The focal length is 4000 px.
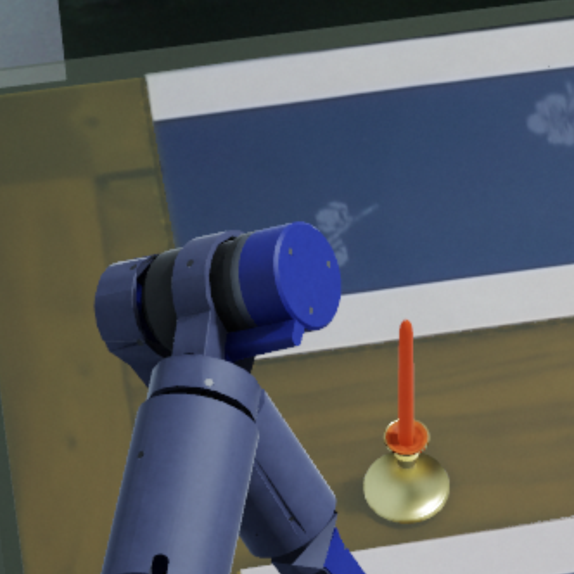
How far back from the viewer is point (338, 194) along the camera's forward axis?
10.667ft

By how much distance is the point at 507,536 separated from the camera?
10.014 ft

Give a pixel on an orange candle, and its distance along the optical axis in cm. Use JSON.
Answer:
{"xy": [407, 357], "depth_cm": 293.5}

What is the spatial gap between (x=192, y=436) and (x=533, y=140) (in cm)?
101.7

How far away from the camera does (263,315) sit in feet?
7.736

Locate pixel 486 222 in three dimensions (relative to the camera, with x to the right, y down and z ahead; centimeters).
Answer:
(16.1, -5.2, 323.1)

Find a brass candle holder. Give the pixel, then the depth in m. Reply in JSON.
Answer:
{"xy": [400, 476], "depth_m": 3.062}

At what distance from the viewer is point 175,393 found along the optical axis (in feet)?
7.829

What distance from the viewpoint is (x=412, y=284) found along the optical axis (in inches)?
125.82

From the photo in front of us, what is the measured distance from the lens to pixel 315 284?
7.782 ft

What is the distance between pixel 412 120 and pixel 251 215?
0.163 metres

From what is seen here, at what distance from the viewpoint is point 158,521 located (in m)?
2.290

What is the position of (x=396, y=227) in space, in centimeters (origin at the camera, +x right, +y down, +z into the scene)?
(8.9, -4.8, 323.0)

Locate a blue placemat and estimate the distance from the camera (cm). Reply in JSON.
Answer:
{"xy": [370, 153], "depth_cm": 327.6}

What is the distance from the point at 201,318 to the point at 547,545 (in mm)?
742

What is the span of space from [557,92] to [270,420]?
2.969 feet

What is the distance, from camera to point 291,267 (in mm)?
2355
